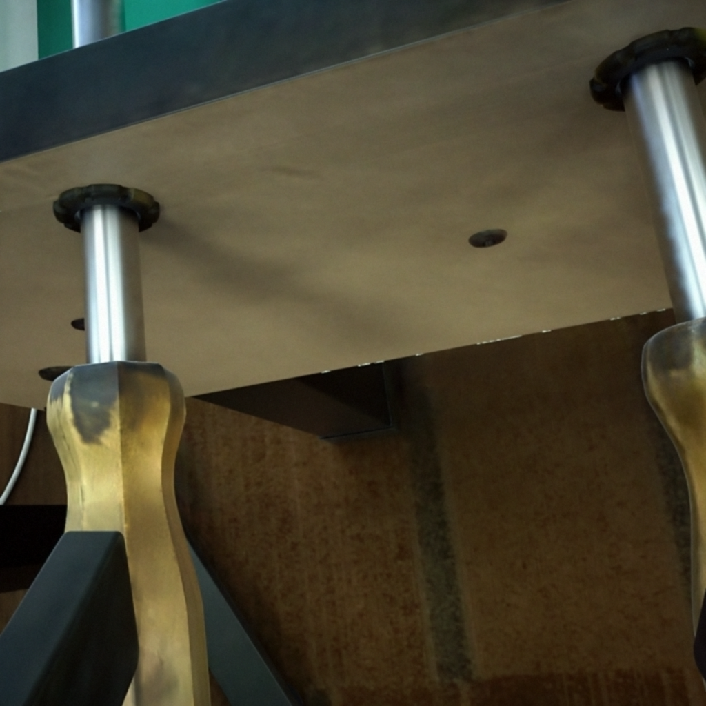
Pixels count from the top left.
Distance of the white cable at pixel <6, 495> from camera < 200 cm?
Yes.

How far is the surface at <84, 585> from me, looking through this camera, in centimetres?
Around 8.1 cm.

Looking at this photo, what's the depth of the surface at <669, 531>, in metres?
Roughly 0.890 m.

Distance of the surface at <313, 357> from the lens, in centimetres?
Its depth is about 41.8 cm.

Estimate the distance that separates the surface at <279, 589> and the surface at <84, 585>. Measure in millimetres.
Close to 976 mm.

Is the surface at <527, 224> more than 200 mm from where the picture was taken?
Yes.

